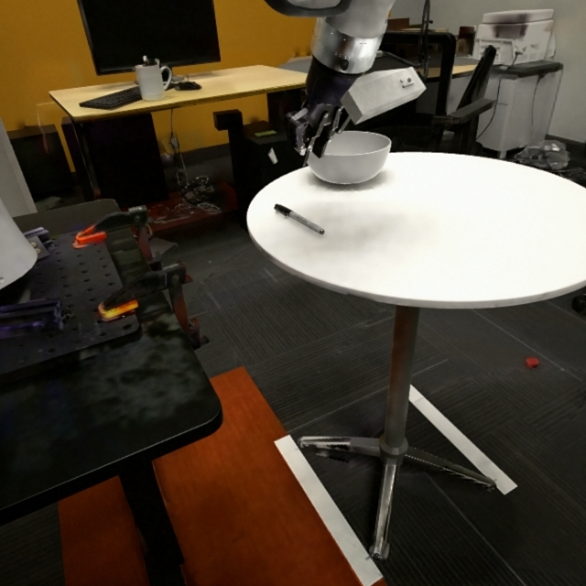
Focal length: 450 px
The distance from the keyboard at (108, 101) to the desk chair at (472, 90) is 1.6 m.
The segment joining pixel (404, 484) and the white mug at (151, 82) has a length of 1.6 m.
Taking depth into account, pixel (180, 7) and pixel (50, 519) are 2.1 m apart.
